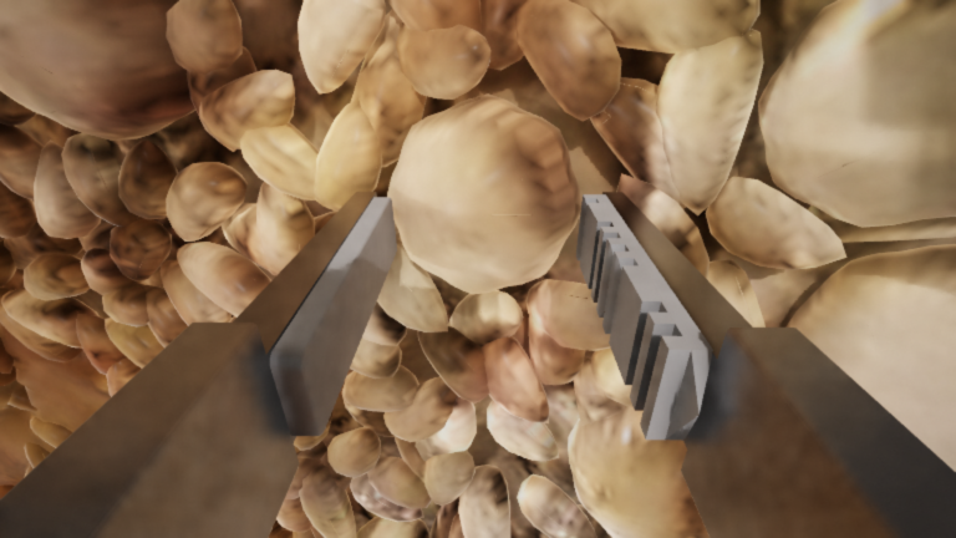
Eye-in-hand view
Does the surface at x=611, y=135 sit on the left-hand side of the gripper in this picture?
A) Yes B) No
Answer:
B)
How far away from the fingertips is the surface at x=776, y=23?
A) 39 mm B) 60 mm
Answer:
B)
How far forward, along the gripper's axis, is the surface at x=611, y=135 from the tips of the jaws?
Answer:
7 mm.
